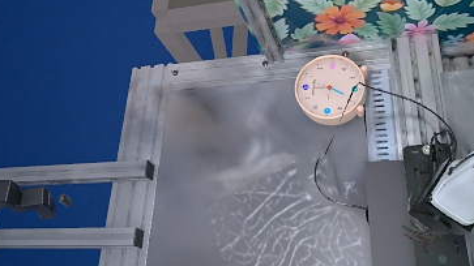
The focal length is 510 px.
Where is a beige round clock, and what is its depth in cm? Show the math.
Location: (325, 94)
Edges: (295, 89), (365, 89)
Span in the image = 365 - 295 = 70 px
True span: about 12.0 cm
Depth = focal length * true span / span in the image = 510 * 12.0 / 70 = 87.4 cm
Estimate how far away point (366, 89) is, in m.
0.89
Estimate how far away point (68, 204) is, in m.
0.84
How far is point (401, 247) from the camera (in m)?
0.75
